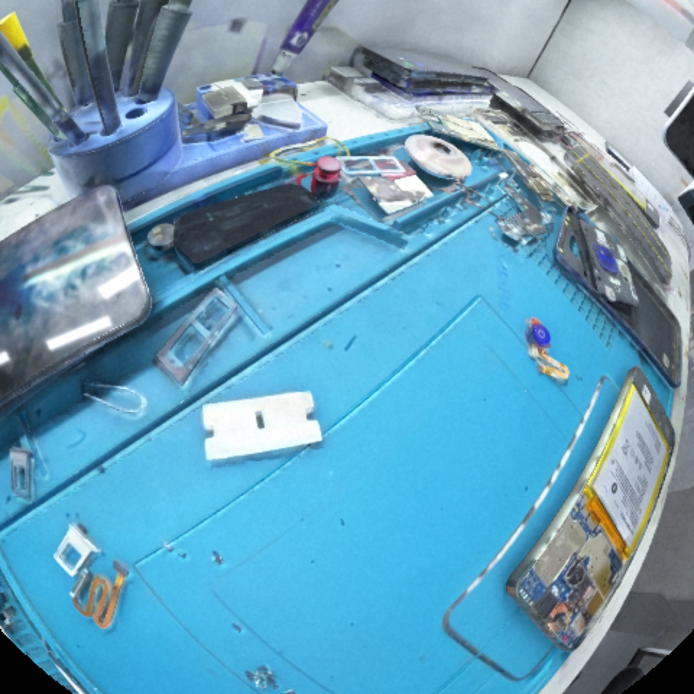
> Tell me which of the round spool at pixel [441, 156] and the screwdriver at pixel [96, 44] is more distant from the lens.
round spool
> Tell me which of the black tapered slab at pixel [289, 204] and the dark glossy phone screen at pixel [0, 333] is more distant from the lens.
black tapered slab
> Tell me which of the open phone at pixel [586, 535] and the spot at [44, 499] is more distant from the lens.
open phone at pixel [586, 535]
